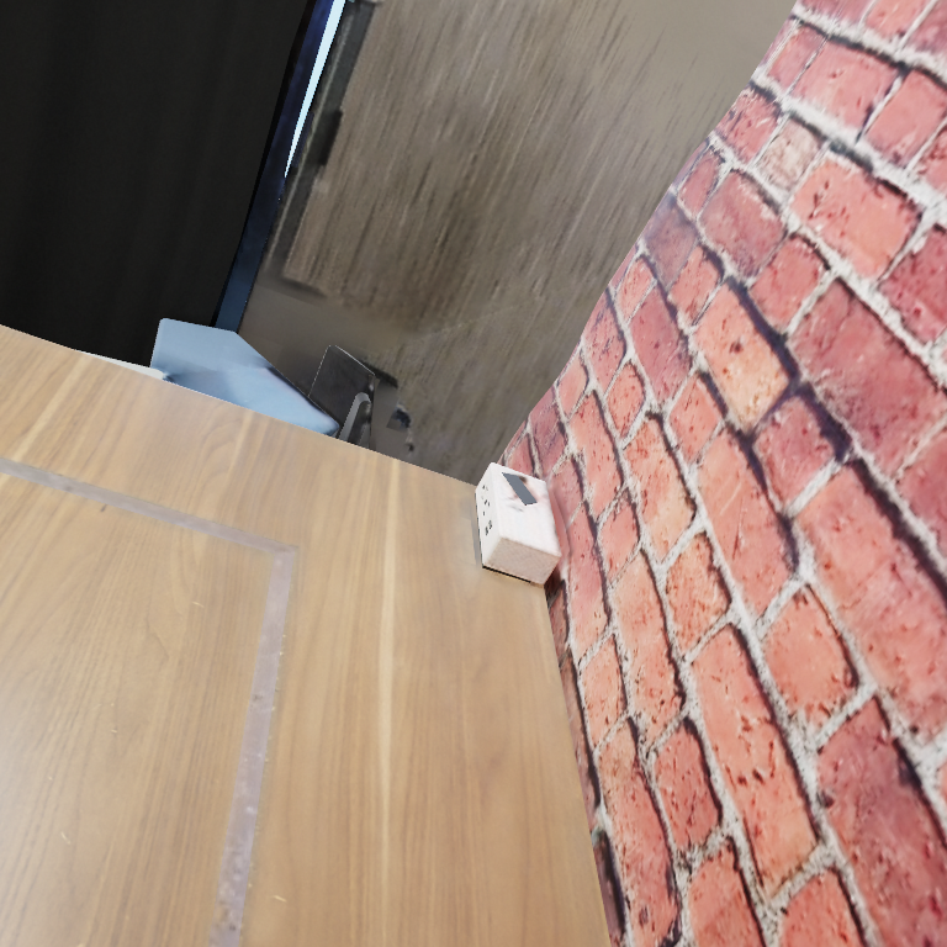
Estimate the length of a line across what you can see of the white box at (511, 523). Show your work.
Physical size ~ 8.1 cm
Endpoints: (478, 527), (553, 519)
Size in the image = sqrt((553 - 478)**2 + (527 - 519)**2) = 75 px
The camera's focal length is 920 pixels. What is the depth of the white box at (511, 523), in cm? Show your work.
Depth = focal length * physical size / size in the image = 920 * 8.1 / 75 = 99.4 cm
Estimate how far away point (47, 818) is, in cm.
55.3
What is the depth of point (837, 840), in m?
0.487
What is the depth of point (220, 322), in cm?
220.1
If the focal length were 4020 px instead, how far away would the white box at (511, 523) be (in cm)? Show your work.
Depth = focal length * physical size / size in the image = 4020 * 8.1 / 75 = 434.2 cm
